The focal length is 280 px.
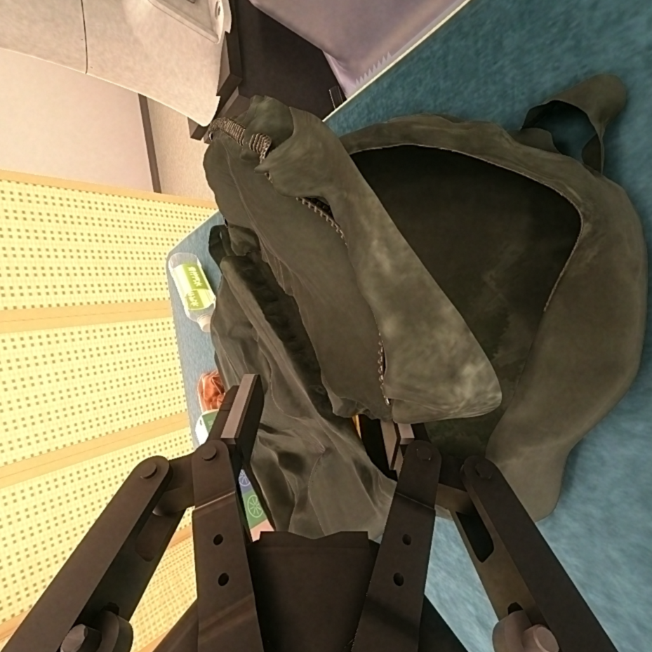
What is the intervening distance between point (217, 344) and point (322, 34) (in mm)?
405

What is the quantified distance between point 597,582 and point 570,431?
102 mm

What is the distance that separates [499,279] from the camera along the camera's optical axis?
169 mm

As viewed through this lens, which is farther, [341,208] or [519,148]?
[519,148]

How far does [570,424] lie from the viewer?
0.440 ft

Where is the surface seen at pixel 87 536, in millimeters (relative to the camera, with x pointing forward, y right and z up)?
(78, -67, -59)

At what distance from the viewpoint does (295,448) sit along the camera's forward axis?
0.321 metres

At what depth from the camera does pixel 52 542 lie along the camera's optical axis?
36.08 inches

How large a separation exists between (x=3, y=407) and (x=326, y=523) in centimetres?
113.9

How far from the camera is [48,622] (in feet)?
0.208

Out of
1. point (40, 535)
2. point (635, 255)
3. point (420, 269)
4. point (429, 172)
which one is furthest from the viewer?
point (40, 535)

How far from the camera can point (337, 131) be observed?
26.0 centimetres

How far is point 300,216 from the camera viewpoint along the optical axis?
0.102 meters

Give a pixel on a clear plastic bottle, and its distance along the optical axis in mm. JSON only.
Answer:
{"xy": [194, 287], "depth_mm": 514}

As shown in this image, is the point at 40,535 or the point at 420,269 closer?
the point at 420,269

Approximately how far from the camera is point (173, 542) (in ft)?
3.686

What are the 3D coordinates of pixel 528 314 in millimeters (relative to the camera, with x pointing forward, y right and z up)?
(164, 118, 7)
